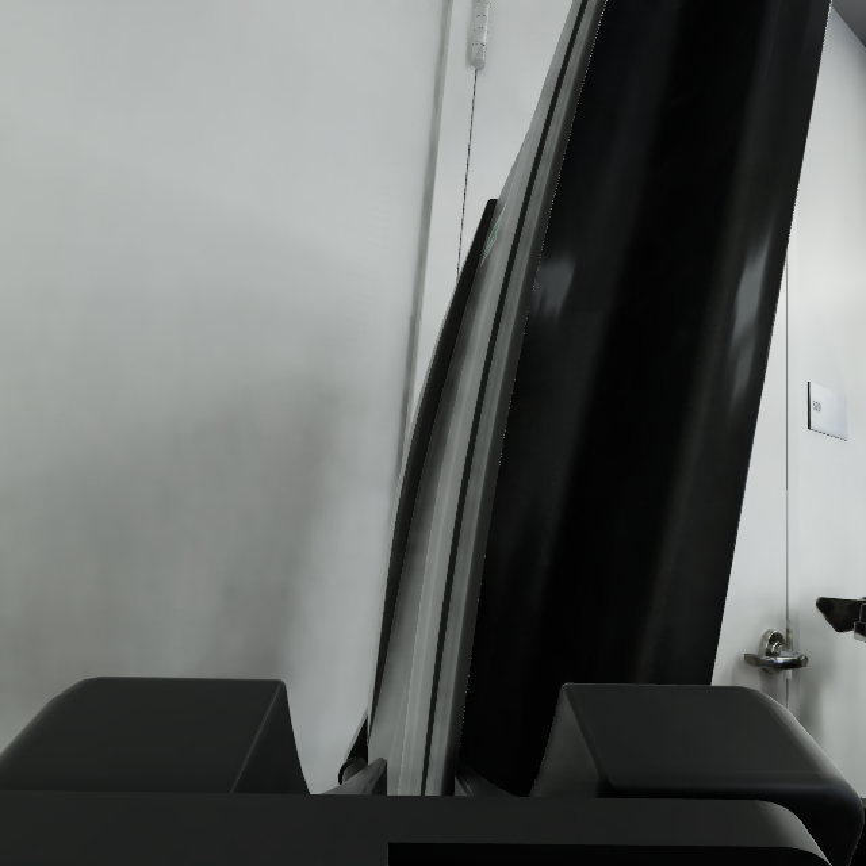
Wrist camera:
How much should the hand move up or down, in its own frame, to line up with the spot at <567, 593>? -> 0.045 m up.
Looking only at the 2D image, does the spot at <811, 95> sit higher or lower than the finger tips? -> Higher.
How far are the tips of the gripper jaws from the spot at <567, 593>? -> 0.063 m.
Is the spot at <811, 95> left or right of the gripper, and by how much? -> 0.099 m to the right.
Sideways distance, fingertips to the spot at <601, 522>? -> 0.050 m to the right.
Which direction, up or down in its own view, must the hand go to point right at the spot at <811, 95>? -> Up.
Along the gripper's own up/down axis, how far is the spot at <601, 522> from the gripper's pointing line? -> 0.065 m up.
